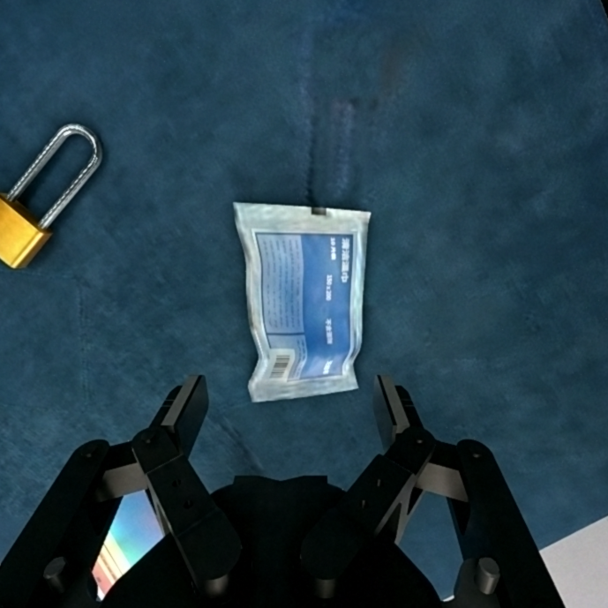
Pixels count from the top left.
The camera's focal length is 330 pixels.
depth reading for the spot at x=78, y=302: 233 millimetres
nearer of the spot at x=256, y=548 and the spot at x=601, y=349: the spot at x=256, y=548
spatial distance the spot at x=601, y=349 to the yellow padlock at x=24, y=228: 404 millimetres
